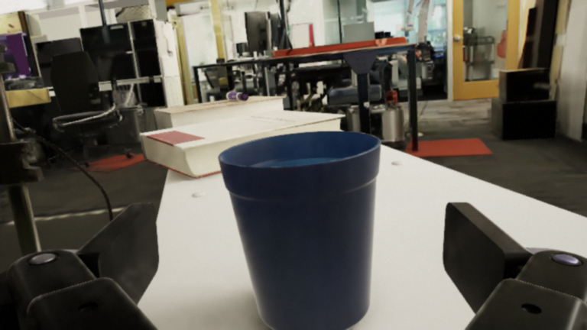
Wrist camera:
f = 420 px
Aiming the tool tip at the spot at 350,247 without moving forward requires 2.2 cm to the right and 2.4 cm down.
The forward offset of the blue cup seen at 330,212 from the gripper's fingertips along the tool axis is 2.9 cm.
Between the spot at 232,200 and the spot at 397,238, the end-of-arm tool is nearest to the spot at 232,200.
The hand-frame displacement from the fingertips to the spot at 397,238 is 6.8 cm to the right, 6.2 cm down and 13.5 cm forward.
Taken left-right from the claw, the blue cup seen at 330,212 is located 1.3 cm to the right.
